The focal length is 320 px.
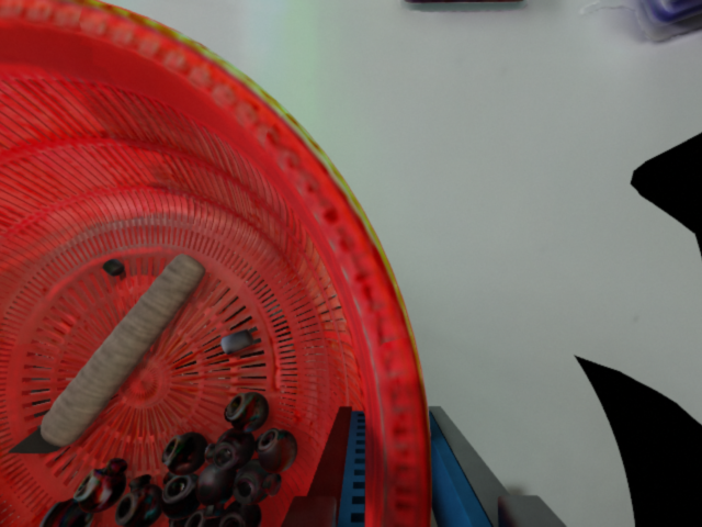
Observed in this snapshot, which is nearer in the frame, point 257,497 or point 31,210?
point 257,497

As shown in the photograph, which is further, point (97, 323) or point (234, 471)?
point (97, 323)

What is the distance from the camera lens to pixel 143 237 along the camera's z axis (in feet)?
0.538

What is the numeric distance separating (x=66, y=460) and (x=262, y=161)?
175 millimetres

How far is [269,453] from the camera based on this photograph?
0.134 meters

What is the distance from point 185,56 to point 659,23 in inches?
9.93

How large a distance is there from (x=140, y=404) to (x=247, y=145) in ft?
0.448

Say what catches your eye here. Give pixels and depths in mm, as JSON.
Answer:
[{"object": "wrapped trimming knife", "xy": [156, 304], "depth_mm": 148}]

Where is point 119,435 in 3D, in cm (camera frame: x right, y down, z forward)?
(-10.8, 8.1, 15.6)

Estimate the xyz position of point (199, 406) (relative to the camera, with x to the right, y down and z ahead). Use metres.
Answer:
(-0.071, 0.068, 0.155)

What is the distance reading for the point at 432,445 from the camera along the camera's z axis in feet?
0.233

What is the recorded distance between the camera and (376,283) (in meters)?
0.076

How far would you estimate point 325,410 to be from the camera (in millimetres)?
142

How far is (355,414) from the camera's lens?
0.088 meters

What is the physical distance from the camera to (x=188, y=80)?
85 mm

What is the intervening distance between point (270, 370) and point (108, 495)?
0.080 meters

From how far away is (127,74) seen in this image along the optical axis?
0.096 metres
